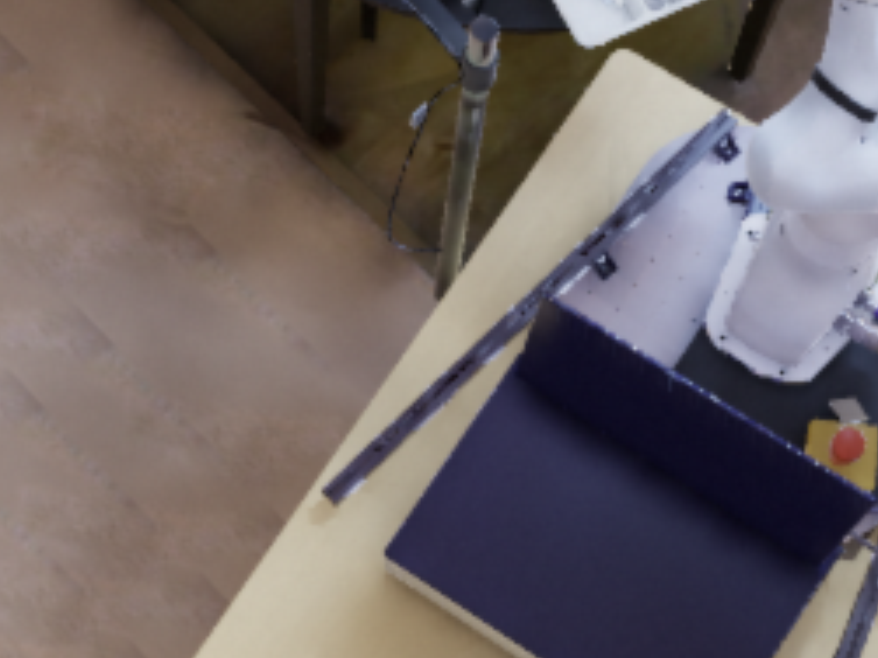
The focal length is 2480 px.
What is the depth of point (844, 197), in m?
2.582
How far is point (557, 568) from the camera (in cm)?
279.1
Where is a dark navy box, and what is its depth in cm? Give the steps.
Location: (690, 523)
Edge pixels: (469, 423), (786, 633)
Span in pixels = √((786 − 469)² + (633 − 423)²) = 380 px
Actual span ≈ 42.0 cm
Distance from the camera = focal length × actual span ÷ span in pixels = 2480 × 42.0 ÷ 380 = 274.1 cm
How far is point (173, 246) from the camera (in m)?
3.980
